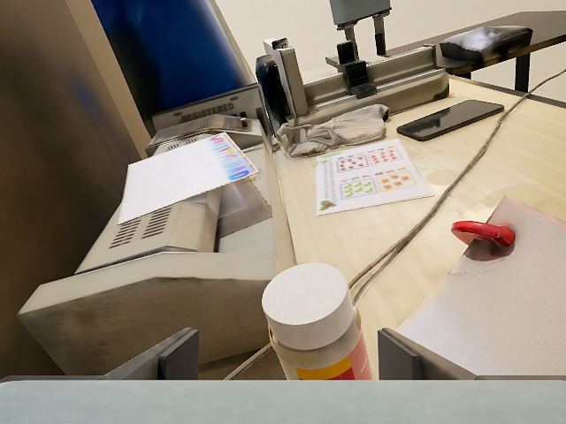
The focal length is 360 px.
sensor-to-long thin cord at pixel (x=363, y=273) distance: 35.3 cm
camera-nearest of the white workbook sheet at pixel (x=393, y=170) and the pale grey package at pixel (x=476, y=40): the white workbook sheet
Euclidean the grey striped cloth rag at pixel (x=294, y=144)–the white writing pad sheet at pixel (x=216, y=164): 30.7 cm
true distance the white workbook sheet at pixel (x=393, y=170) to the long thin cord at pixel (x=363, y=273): 24.6 cm
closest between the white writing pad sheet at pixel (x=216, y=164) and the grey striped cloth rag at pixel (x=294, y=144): the white writing pad sheet
